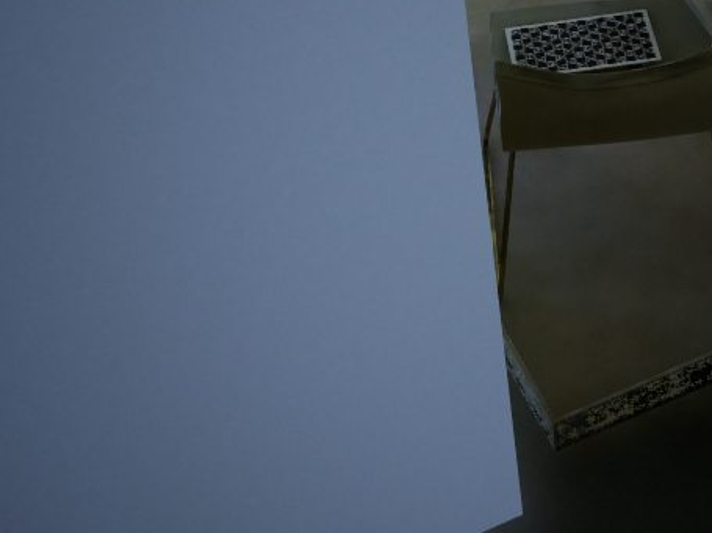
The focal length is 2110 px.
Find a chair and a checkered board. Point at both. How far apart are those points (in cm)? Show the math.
Chair: pixel (692, 107), depth ≈ 413.0 cm
Checkered board: pixel (606, 46), depth ≈ 434.6 cm
Gap in the image plane ≈ 20.4 cm
Depth gap = 434.6 - 413.0 = 21.6 cm
Straight-line distance = √(gap in the image plane² + depth gap²) = √(20.4² + 21.6²) = 29.7 cm
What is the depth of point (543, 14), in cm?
445.9
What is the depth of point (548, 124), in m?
4.117
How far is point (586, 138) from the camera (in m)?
4.178
